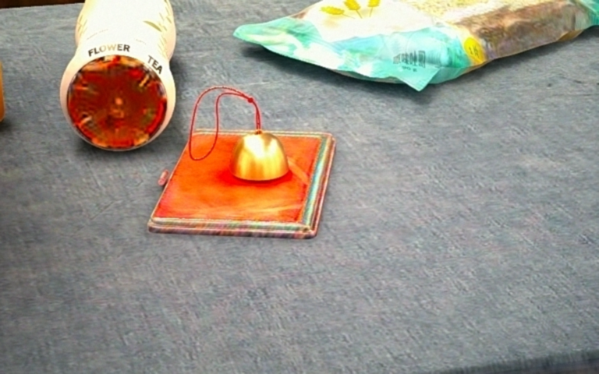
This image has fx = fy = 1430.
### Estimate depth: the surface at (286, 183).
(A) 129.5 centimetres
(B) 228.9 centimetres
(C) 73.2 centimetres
(C) 73.2 centimetres

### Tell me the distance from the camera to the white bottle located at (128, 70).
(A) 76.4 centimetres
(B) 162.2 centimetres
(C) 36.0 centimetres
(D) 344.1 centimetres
(A) 76.4 centimetres

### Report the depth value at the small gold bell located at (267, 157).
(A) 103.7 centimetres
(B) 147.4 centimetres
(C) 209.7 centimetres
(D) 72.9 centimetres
(D) 72.9 centimetres

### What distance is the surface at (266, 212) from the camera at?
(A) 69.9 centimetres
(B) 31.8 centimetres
(A) 69.9 centimetres

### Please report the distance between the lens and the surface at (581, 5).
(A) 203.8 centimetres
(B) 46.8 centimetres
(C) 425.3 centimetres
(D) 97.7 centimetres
(D) 97.7 centimetres

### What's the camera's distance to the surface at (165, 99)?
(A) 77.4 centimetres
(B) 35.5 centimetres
(A) 77.4 centimetres

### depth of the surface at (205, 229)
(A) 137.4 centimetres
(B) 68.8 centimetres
(B) 68.8 centimetres

